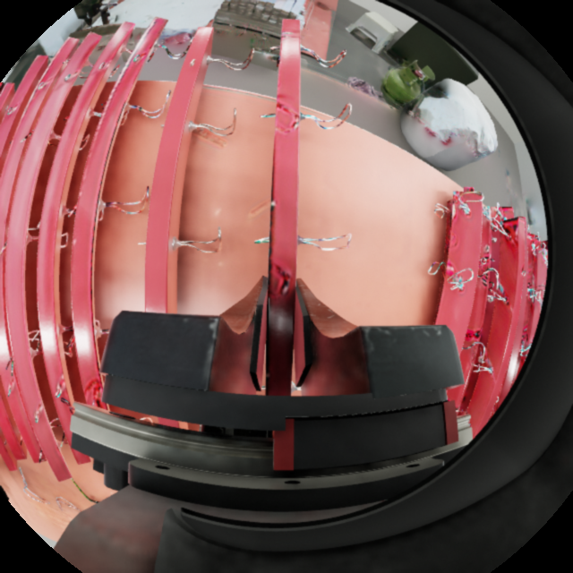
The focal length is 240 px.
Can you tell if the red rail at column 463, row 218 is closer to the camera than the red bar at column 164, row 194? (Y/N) N
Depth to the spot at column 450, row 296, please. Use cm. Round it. Depth: 21 cm.
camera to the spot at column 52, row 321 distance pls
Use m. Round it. That's 0.11 m.
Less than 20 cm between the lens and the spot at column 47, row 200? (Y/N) Y
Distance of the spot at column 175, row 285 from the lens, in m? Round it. 0.17 m.
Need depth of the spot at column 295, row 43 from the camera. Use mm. Approximately 117 mm.
